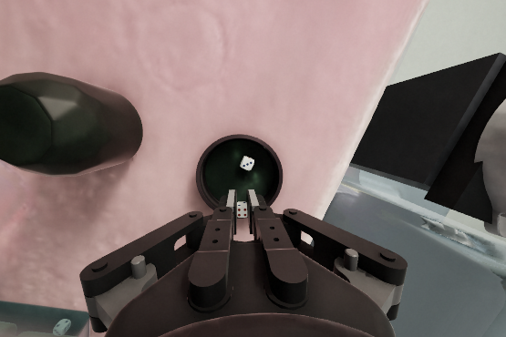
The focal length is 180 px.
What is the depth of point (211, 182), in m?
0.181
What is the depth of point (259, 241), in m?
0.085
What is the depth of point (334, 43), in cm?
16.1
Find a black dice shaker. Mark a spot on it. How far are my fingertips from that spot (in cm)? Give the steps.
Where the fingertips would meet: at (242, 204), depth ≈ 15.3 cm
Black dice shaker: at (95, 118), depth ≈ 11.8 cm
Ahead = object depth - fingertip depth = 11.8 - 15.3 = -3.5 cm
Right of the fingertips ≈ -9.9 cm
Down from the fingertips ≈ -6.4 cm
Straight-line distance = sqrt(ahead^2 + right^2 + down^2) = sqrt((-3.5)^2 + (-9.9)^2 + (-6.4)^2) = 12.3 cm
